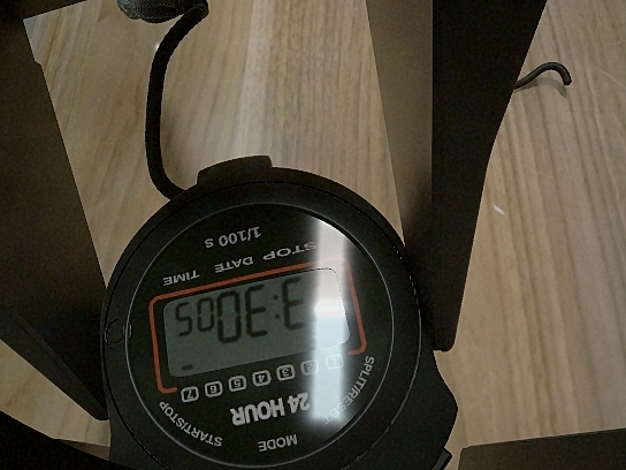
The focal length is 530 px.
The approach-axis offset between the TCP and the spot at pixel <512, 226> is 12.4cm.
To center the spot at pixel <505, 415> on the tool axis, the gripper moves 8.2cm to the right and 3.8cm down.
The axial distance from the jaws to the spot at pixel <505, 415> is 7.0cm.
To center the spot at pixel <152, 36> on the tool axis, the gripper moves 6.4cm to the left and 9.4cm up.
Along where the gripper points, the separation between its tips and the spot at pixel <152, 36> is 19.8cm.
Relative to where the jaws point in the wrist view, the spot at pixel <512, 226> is 1.8cm up.
